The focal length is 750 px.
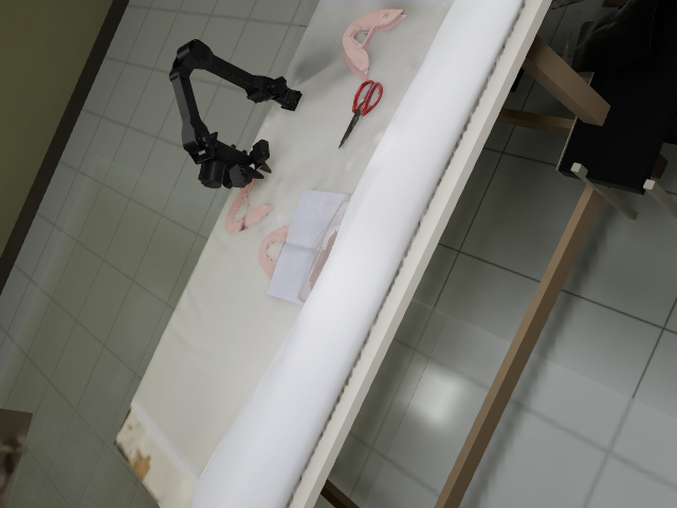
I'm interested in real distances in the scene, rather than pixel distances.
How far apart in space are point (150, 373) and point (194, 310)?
0.859 ft

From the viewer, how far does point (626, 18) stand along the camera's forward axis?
1974mm

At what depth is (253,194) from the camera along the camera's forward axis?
2.323 metres

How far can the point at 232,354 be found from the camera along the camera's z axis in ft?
6.984

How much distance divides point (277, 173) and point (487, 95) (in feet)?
2.458

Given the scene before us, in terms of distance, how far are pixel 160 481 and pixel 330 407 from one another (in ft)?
2.384

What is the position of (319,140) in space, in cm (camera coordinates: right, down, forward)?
(-5.3, -32.8, 216.7)

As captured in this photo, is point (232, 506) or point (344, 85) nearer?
point (232, 506)

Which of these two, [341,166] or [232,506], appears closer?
[232,506]

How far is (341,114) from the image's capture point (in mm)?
2134

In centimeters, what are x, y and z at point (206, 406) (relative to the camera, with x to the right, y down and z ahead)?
(-37.4, 43.4, 213.2)

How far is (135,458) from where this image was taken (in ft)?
7.565

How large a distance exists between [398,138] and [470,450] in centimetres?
98.5

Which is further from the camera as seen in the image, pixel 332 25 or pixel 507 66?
pixel 332 25

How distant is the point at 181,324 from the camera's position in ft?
7.782

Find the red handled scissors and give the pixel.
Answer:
(357,113)

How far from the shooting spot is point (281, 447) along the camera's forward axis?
170.3 cm

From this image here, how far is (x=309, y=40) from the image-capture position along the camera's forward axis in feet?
7.824
